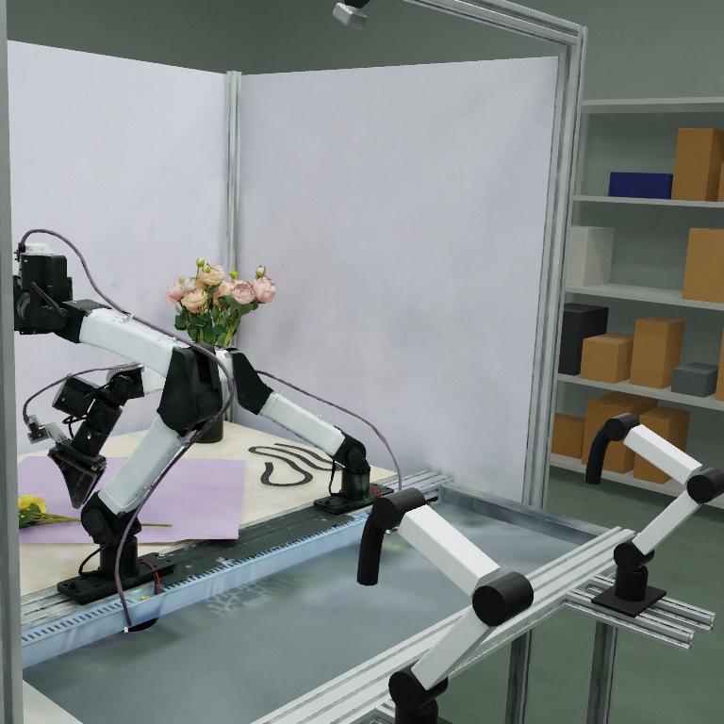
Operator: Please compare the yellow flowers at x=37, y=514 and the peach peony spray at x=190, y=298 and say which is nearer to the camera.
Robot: The nearer one is the yellow flowers.
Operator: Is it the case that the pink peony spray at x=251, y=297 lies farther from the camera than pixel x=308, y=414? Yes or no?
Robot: yes
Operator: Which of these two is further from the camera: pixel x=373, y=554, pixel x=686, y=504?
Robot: The more distant is pixel x=686, y=504.
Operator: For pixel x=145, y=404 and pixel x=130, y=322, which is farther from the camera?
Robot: My answer is pixel x=145, y=404.
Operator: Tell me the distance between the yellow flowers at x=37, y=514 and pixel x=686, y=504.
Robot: roughly 1.2 m
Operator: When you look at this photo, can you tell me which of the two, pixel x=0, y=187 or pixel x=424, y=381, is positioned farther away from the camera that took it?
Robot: That's pixel x=424, y=381.
